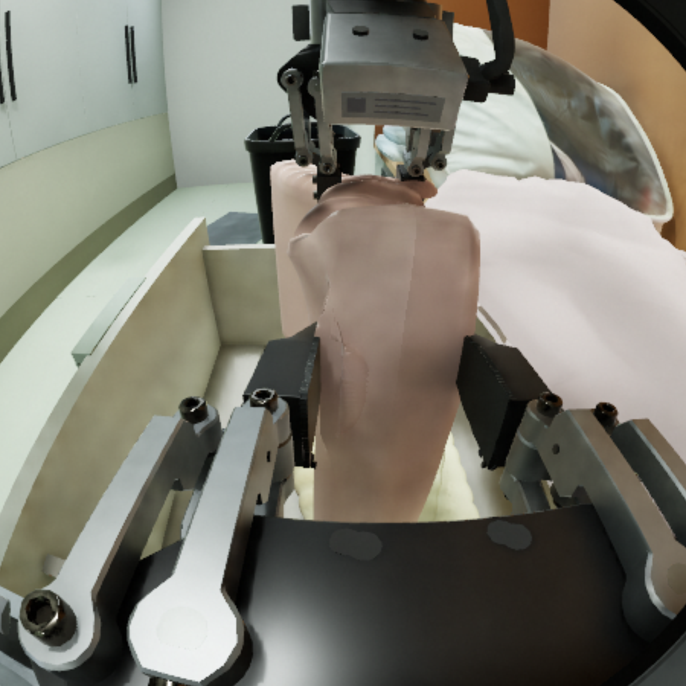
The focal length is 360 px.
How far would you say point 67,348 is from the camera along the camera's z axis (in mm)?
1012

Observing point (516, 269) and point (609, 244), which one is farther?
point (609, 244)

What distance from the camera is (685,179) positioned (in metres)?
0.415

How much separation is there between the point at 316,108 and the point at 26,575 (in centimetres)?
31.4

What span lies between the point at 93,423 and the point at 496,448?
0.282 m

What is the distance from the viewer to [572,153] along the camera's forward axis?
416 millimetres

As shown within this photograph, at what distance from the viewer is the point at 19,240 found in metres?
0.974

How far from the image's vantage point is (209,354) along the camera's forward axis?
1.772 ft

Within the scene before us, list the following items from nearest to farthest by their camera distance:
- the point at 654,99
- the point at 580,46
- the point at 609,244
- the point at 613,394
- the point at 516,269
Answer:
the point at 613,394
the point at 516,269
the point at 609,244
the point at 654,99
the point at 580,46

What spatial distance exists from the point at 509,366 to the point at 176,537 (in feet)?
1.328

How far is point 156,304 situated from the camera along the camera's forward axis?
35.1cm

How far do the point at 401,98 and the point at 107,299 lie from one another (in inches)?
59.81

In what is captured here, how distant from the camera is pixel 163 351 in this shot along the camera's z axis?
1.224ft

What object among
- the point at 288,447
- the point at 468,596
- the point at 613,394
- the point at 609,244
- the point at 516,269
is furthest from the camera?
the point at 609,244

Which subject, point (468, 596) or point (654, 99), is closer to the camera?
point (468, 596)

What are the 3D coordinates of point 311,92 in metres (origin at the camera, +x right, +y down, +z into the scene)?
(-0.013, -0.115, 0.138)

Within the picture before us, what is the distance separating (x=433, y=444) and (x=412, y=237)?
0.075m

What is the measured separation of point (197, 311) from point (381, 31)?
0.454 m

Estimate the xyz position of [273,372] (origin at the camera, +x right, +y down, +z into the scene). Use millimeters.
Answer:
(-16, 7, 80)

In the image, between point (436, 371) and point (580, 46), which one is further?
point (580, 46)

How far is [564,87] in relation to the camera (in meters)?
0.481

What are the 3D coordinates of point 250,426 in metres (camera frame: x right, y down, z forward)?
(-0.013, 0.012, 0.050)

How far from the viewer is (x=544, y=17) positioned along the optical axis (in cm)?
65.7
